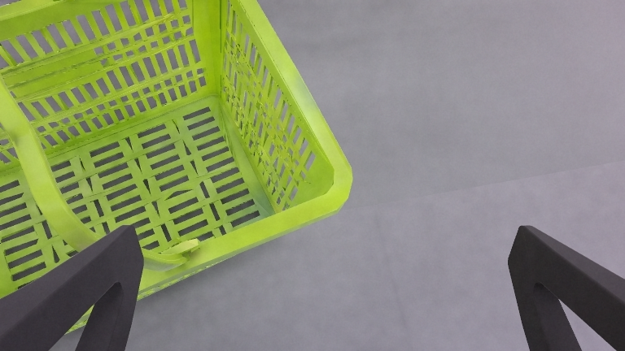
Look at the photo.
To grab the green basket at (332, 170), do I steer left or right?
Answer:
Right
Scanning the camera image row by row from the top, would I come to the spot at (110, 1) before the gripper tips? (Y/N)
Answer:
Y
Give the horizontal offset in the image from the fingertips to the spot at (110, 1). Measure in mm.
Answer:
Left by 170 millimeters
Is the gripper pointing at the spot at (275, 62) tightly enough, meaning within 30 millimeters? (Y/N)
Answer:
N
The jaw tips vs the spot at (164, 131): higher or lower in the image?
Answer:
Lower
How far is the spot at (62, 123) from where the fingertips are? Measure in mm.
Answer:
437 millimeters
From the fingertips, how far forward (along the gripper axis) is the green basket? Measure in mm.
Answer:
187 millimeters
